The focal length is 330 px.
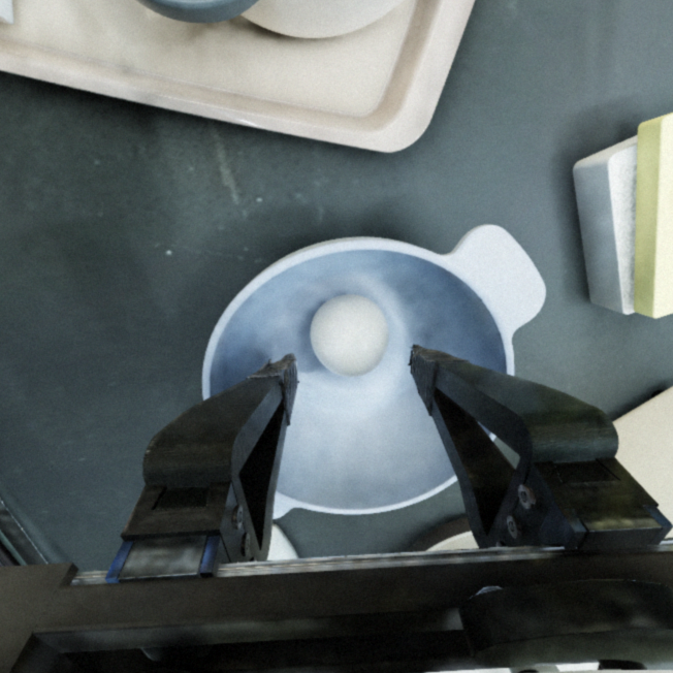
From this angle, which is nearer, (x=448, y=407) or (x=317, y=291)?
(x=448, y=407)

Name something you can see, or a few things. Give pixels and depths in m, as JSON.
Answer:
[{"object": "white egg", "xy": [335, 329], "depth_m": 0.145}]

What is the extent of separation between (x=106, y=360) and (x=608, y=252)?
251 millimetres

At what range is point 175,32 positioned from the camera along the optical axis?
0.427 feet

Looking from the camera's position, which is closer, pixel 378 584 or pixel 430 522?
pixel 378 584

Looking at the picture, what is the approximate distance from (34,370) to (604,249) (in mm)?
290

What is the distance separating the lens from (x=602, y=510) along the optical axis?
6.3cm

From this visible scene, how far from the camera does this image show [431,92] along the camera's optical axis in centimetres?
13.0

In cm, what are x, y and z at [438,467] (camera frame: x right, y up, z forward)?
(4.7, -6.1, 15.3)

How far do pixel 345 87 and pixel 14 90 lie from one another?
13.4cm

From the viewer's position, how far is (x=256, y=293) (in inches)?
5.36

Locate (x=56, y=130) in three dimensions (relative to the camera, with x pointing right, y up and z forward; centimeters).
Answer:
(-11.8, 8.6, 14.1)

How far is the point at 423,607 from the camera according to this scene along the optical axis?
0.174ft

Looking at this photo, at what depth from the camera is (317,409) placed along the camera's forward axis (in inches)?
7.36

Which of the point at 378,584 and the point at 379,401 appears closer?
the point at 378,584

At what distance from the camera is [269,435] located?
0.389 feet

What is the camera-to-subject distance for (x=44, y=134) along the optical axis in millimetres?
142

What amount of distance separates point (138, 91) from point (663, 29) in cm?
20.6
